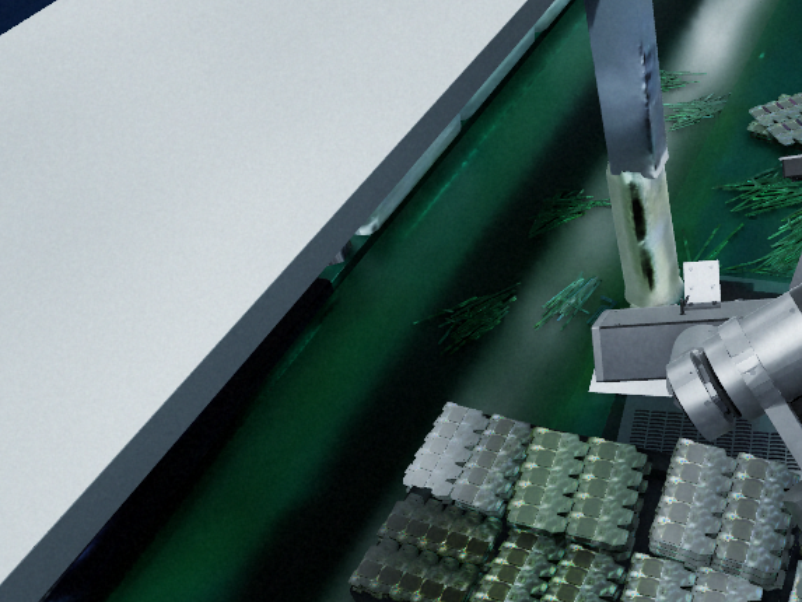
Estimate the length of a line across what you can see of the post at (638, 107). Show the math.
Real size: about 6.4 cm
Endpoints: (600, 111), (663, 105)
Size in the image = sqrt((663 - 600)^2 + (111 - 105)^2) = 63 px
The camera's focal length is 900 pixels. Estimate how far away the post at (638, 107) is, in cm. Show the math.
Distance = focal length * real size / size in the image = 900 * 6.4 / 63 = 91.4 cm
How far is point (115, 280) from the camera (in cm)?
46.8
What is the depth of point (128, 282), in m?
0.465
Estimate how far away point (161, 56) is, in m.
0.669
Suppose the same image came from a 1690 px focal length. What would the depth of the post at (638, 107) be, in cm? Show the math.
Distance = focal length * real size / size in the image = 1690 * 6.4 / 63 = 171.7 cm
